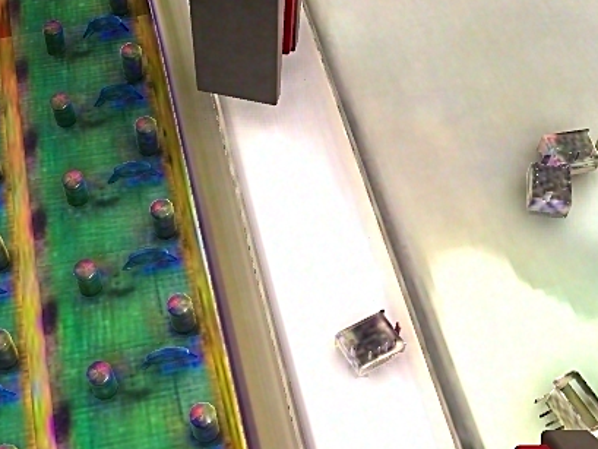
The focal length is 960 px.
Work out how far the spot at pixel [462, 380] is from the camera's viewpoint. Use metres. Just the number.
0.234
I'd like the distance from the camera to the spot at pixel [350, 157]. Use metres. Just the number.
0.274
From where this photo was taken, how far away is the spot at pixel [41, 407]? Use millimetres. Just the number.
234
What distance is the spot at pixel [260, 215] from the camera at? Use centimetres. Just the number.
26.2
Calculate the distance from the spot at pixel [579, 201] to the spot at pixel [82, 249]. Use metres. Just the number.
0.138
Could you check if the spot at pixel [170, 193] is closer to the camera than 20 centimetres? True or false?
False.
